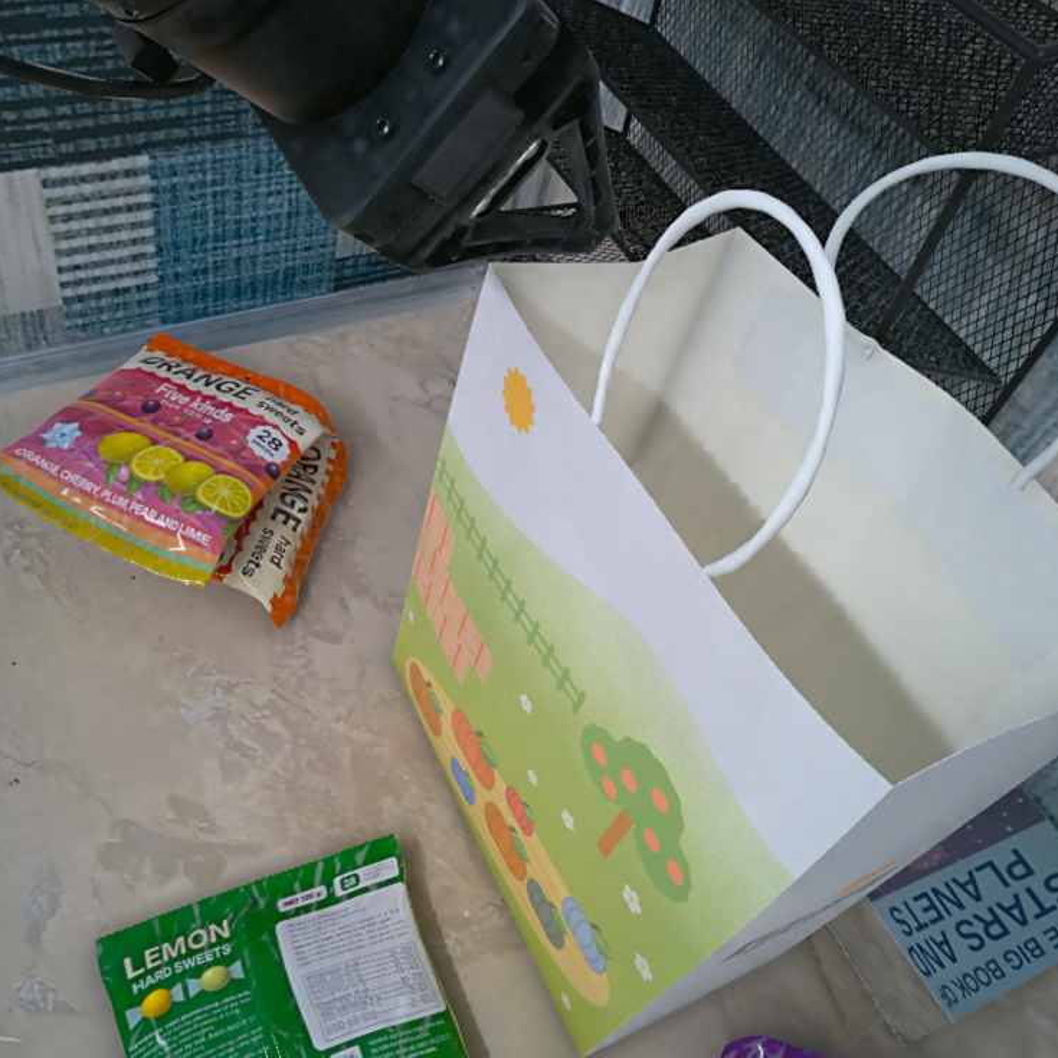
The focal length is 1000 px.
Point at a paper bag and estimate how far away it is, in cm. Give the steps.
Location: (632, 576)
Edge pixels: (655, 246), (941, 840)
Size in the image = √((941 − 655)² + (840 − 246)²) = 659 px
True size ≈ 21.8 cm
Distance = focal length × true size / size in the image = 1000 × 21.8 / 659 = 33.1 cm
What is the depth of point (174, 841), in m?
0.470
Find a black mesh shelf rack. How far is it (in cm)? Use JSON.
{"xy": [639, 58], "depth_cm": 54.1}
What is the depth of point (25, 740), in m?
0.492
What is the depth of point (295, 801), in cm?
49.0
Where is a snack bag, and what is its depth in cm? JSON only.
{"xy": [154, 467], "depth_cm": 51.3}
